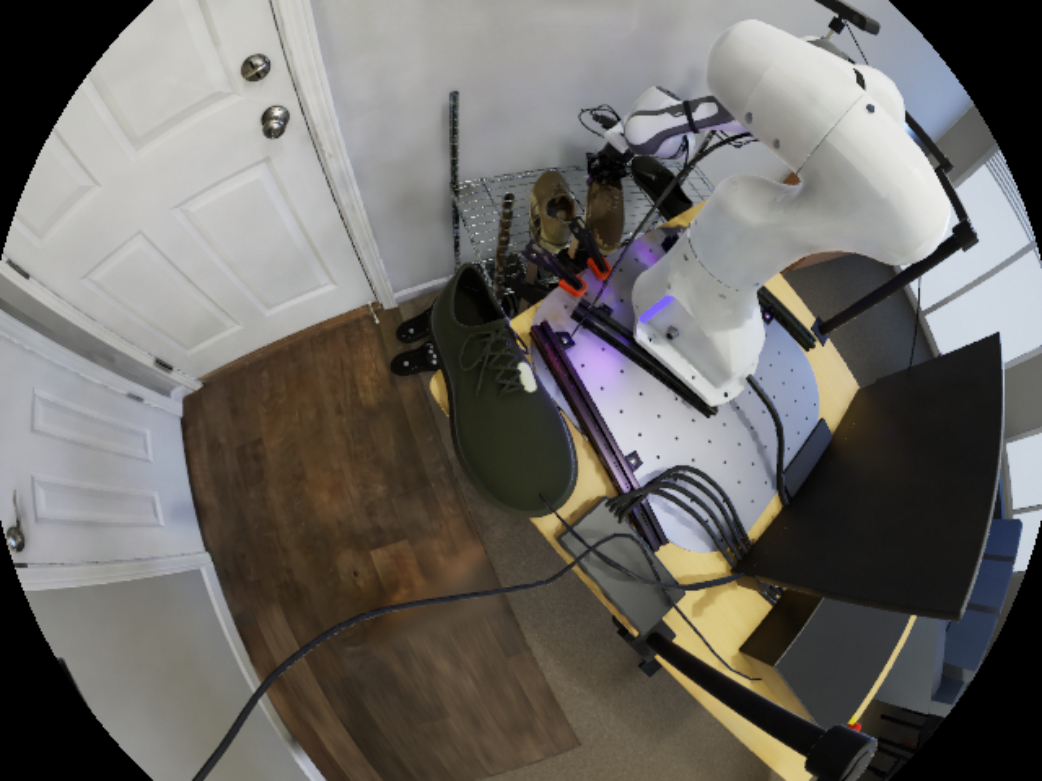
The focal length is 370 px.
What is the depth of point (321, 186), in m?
0.76
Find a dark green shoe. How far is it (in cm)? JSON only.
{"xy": [489, 383], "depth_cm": 39.7}
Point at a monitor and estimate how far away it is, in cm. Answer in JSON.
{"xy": [891, 510], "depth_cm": 25.8}
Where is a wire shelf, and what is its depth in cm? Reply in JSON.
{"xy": [507, 218], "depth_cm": 59.1}
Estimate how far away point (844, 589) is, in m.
0.23
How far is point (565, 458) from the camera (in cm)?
41.0
